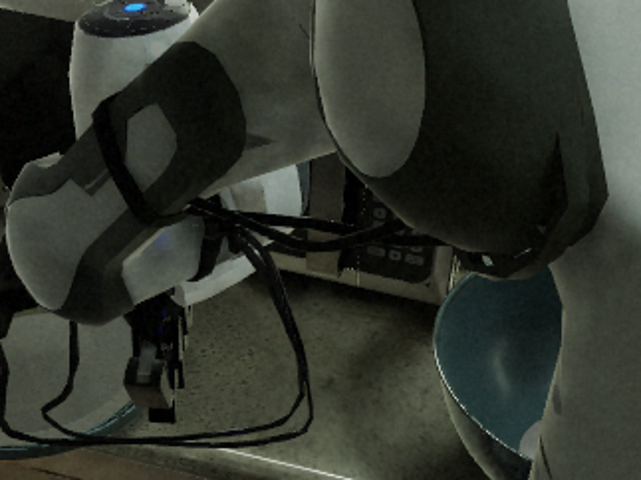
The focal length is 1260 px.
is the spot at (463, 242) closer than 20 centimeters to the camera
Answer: No.
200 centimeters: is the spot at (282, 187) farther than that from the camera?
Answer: No.
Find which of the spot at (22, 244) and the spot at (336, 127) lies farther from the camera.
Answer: The spot at (22, 244).
